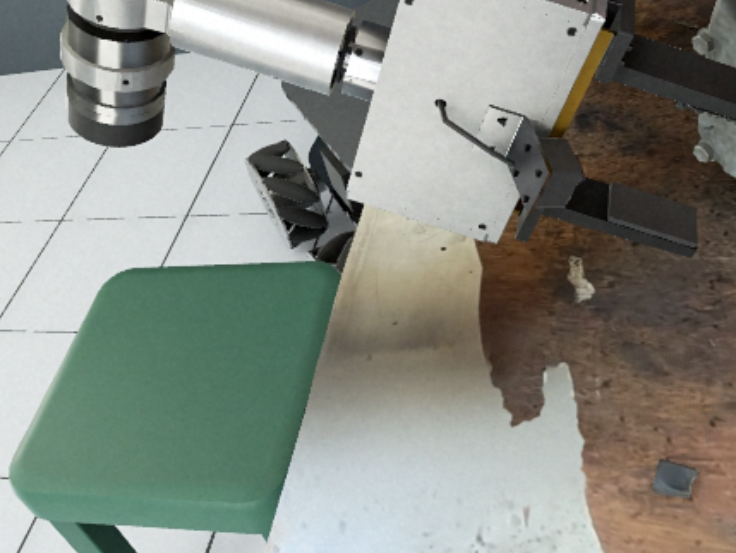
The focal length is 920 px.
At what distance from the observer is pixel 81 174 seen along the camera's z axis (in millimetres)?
2010

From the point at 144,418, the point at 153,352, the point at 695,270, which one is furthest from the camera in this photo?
the point at 153,352

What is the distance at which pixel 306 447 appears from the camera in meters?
0.522

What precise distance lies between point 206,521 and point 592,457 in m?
0.456

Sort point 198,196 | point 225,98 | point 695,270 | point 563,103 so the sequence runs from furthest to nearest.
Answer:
point 225,98
point 198,196
point 695,270
point 563,103

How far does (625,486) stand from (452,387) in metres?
0.110

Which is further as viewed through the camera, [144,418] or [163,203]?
[163,203]

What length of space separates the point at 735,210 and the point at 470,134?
235 millimetres

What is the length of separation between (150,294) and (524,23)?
0.714 metres

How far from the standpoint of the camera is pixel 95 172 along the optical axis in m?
2.001

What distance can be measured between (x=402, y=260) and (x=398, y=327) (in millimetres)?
58

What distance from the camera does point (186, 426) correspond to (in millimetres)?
871

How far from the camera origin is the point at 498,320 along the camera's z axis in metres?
0.553

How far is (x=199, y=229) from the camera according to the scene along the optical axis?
177.2 centimetres

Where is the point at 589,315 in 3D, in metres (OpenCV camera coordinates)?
(0.128, 0.022, 0.540)

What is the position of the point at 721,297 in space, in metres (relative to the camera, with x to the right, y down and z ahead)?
(0.199, 0.012, 0.526)

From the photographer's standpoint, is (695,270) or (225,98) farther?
(225,98)

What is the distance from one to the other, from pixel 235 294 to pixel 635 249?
515 millimetres

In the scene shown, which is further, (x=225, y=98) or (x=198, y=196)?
(x=225, y=98)

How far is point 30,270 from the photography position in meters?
1.807

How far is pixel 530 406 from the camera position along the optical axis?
506 millimetres

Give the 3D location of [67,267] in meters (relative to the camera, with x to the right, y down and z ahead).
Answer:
(-0.588, -0.018, 1.790)

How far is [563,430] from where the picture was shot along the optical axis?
0.491m
